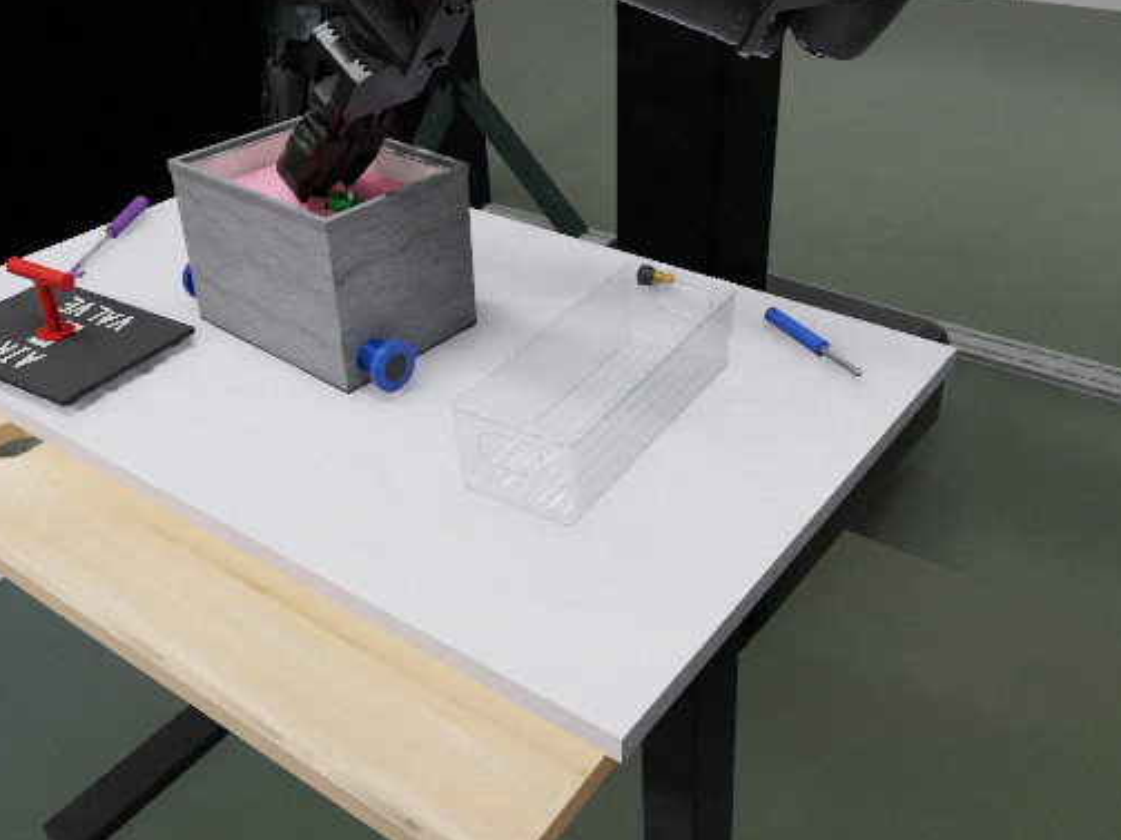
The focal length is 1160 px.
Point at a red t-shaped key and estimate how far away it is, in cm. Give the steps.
Location: (23, 268)
Opposite edges: (35, 263), (67, 336)
Apparent size = sqrt((67 - 35)**2 + (336 - 263)**2) = 80 px
True size ~ 6.7 cm
Distance = focal length * true size / apparent size = 1160 * 6.7 / 80 = 97.2 cm
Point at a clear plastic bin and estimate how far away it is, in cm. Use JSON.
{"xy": [542, 455], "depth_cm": 74.6}
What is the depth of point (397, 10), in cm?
82.1
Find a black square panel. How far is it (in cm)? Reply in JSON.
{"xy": [101, 342], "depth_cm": 96.8}
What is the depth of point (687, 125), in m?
1.370
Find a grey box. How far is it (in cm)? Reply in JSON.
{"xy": [266, 250], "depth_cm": 91.2}
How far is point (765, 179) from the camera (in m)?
1.489
